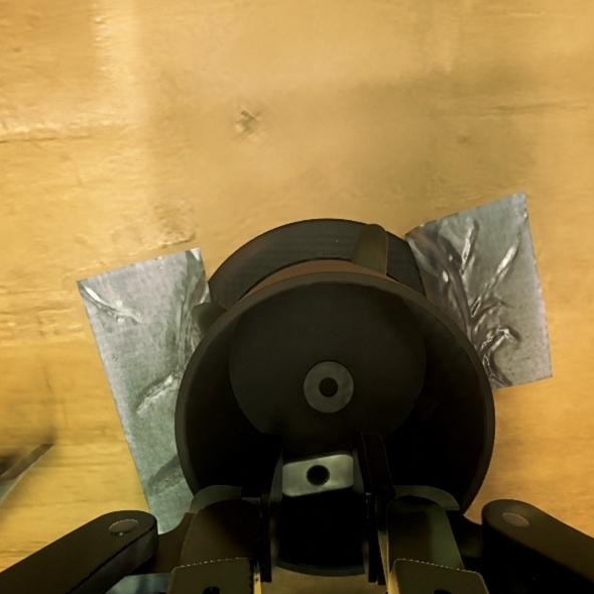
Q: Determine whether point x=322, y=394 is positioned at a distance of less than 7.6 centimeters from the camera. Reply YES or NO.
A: NO.
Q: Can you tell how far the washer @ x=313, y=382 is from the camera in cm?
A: 18.6 centimeters.
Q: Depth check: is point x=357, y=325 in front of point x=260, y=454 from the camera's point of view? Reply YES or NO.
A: NO.
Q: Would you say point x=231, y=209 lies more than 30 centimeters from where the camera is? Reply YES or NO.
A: NO.
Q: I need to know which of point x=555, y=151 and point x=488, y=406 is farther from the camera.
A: Point x=555, y=151.
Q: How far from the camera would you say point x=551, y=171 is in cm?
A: 18.0 centimeters.
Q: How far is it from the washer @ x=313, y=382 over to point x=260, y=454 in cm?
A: 6.4 centimeters.
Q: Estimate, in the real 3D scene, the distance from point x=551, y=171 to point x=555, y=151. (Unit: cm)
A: 0.7 centimeters.
